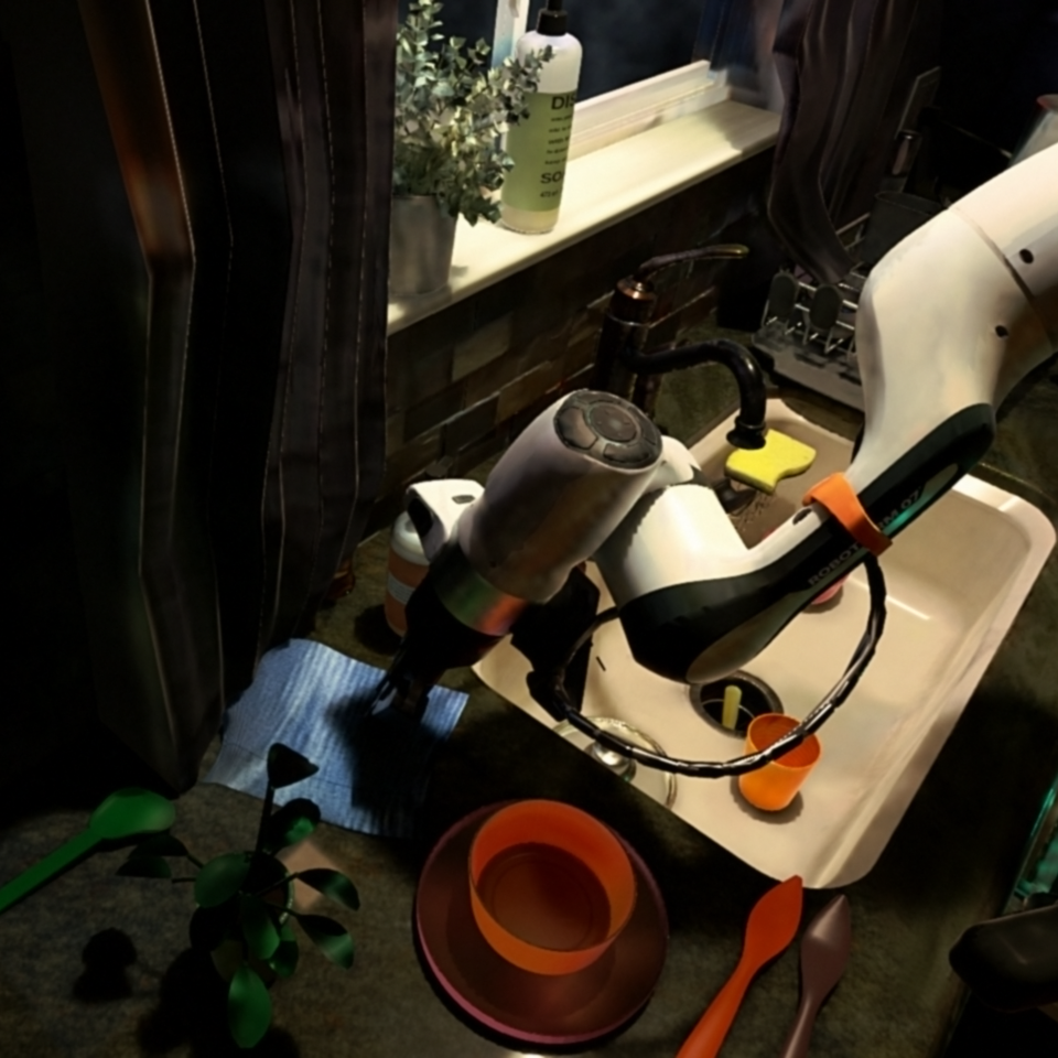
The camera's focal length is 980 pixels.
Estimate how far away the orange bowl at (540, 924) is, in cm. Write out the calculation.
Actual span ~ 12.1 cm
Edges: (483, 821), (608, 945)
Apparent span = sqrt((608 - 483)**2 + (945 - 821)**2) = 176 px
Depth = focal length * actual span / apparent span = 980 * 12.1 / 176 = 67.4 cm
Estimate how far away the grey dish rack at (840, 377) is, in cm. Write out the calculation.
Actual span ~ 12.9 cm
Edges: (801, 384), (843, 290)
Apparent span = sqrt((843 - 801)**2 + (384 - 290)**2) = 103 px
Depth = focal length * actual span / apparent span = 980 * 12.9 / 103 = 122.7 cm
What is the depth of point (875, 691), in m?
1.22
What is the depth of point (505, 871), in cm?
74.1
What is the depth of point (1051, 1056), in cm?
118.8
